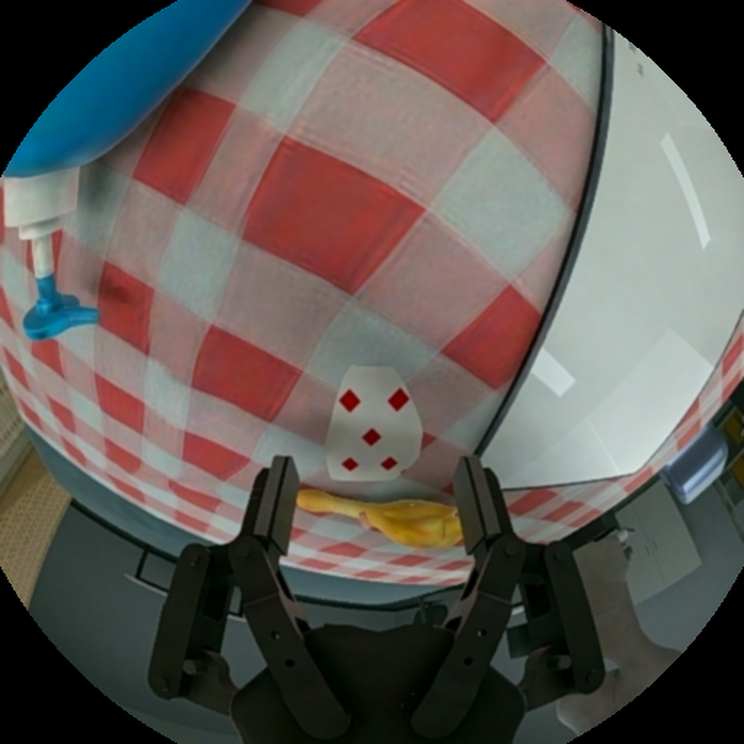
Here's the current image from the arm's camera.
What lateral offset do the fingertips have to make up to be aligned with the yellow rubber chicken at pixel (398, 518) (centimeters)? For the yellow rubber chicken at pixel (398, 518): 1.5 cm to the right.
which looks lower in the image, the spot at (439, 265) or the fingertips In the image, the fingertips appear lower than the spot at (439, 265).
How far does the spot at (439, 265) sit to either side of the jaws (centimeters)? Roughly 2.3 cm to the right for the spot at (439, 265).
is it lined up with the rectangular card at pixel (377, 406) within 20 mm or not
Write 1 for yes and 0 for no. 1
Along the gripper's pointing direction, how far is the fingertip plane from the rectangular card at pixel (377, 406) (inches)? 1.2 in more.
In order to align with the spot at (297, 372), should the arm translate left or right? Confirmed: left.
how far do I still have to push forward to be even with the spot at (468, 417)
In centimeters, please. 3.1 cm forward.
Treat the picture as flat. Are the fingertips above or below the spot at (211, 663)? The fingertips appear above the spot at (211, 663) in the picture.
